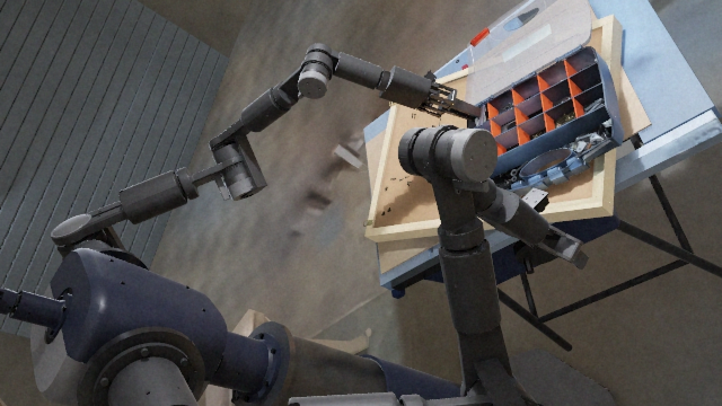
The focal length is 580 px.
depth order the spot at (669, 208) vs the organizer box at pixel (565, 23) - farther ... the spot at (669, 208)
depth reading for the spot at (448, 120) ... 1.37 m
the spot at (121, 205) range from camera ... 1.28 m
